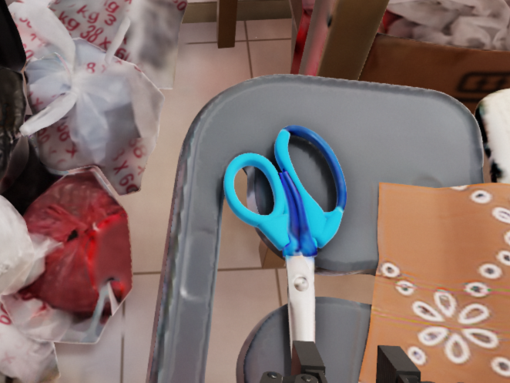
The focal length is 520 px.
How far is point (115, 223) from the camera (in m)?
1.130
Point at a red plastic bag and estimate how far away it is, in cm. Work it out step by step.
Position in the image: (92, 270)
Edges: (50, 341), (101, 177)
Size in the image = sqrt((101 - 50)^2 + (341 - 177)^2) = 172 px
Real size: about 35.4 cm
Distance = focal length * real size / size in the image = 520 * 35.4 / 172 = 107.0 cm
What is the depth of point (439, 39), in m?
0.583
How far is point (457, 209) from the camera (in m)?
0.306
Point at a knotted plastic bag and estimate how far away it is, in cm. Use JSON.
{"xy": [64, 98], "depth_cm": 106.5}
